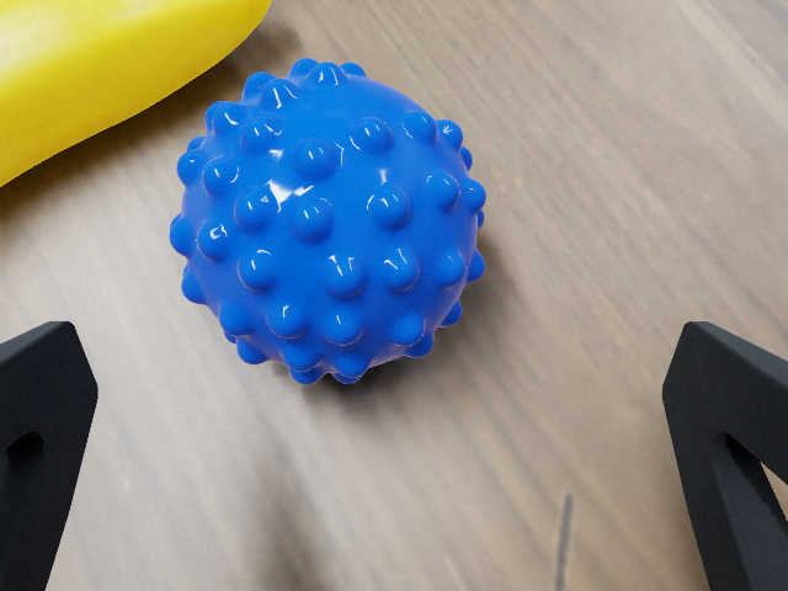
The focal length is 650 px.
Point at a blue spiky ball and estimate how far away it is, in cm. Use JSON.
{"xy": [368, 241], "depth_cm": 10.4}
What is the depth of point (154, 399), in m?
0.15
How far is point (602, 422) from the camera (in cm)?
14.8
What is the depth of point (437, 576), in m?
0.14
